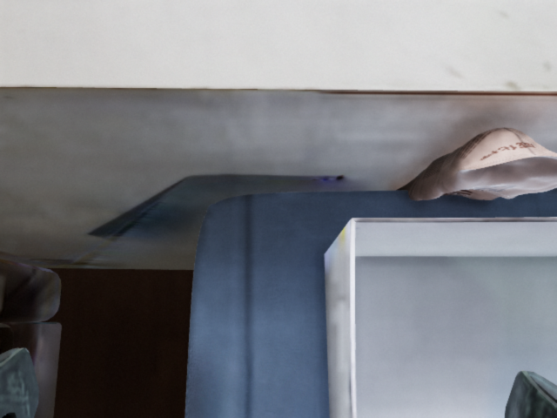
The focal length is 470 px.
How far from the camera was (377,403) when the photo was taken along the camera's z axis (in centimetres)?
30.3

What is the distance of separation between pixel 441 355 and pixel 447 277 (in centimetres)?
5.2

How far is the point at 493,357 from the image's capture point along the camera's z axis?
0.309 metres

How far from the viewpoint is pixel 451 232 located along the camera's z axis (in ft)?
0.782

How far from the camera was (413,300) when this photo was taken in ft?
1.041

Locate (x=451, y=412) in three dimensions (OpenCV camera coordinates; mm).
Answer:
(111, 131, 301)

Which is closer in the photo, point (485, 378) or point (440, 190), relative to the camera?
point (440, 190)

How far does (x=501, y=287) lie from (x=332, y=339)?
5.06 inches

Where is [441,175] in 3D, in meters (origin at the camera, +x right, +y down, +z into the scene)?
(0.094, -0.019, 0.269)

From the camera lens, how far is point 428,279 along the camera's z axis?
0.321m

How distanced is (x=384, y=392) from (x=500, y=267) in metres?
0.116

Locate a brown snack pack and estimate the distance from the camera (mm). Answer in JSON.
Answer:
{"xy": [483, 171], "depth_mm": 225}

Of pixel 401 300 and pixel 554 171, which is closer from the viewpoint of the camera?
pixel 554 171

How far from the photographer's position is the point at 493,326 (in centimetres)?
31.3

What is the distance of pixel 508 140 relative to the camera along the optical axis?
8.80 inches

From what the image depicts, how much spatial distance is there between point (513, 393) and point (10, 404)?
0.096 meters

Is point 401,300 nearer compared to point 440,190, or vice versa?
point 440,190

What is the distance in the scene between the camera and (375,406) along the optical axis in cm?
30.2
